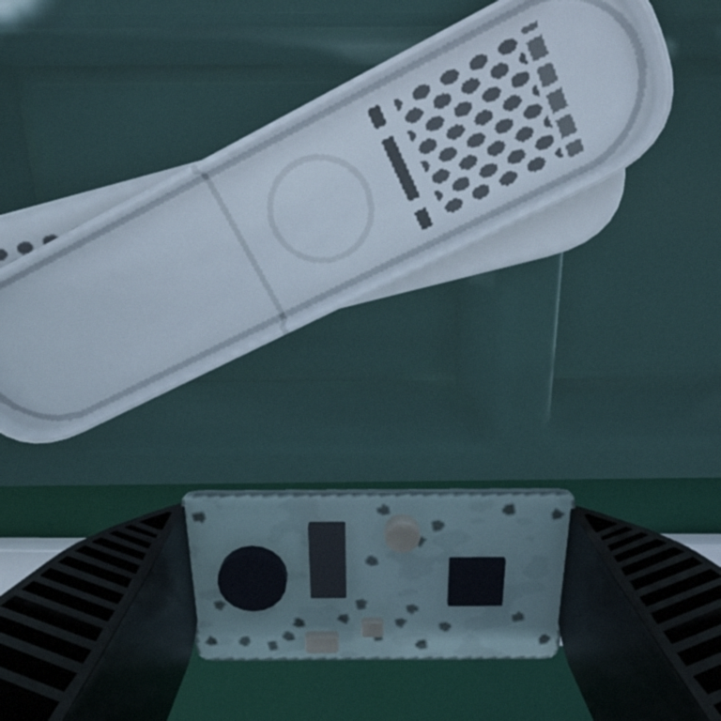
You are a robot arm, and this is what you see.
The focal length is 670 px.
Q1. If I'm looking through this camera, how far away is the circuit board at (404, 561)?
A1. 11.6 cm

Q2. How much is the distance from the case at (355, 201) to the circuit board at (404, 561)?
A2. 6.9 cm

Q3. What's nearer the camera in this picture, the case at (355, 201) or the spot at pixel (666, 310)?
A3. the case at (355, 201)

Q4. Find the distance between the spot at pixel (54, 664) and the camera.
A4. 8.0 cm

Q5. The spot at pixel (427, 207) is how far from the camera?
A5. 13.3 cm

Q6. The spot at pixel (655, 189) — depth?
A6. 16.2 cm

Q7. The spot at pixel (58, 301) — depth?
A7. 14.0 cm

